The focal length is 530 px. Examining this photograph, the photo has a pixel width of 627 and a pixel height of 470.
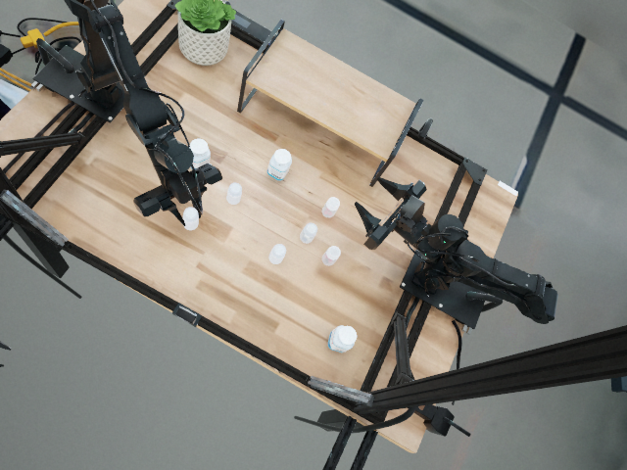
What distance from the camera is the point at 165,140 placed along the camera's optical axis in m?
0.987

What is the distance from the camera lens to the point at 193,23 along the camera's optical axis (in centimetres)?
129.5

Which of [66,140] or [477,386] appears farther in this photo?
[66,140]

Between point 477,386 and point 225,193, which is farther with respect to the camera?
point 225,193

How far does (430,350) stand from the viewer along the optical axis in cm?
128.3

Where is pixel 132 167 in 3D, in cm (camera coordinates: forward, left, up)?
(127.9, 43.7, 16.2)

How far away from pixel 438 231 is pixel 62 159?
867 millimetres

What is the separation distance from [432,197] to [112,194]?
2.698 feet

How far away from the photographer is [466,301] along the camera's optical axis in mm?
1324

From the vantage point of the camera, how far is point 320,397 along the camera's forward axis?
1.186 meters

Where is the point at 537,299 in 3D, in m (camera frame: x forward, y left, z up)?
(1.161, -0.492, -0.141)

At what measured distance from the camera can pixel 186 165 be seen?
101.5cm

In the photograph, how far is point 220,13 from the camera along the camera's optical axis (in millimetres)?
1316

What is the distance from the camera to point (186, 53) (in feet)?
4.585

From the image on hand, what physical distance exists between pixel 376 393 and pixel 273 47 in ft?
2.810

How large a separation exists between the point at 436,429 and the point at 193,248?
68.8 cm

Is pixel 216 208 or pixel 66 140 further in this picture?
pixel 216 208
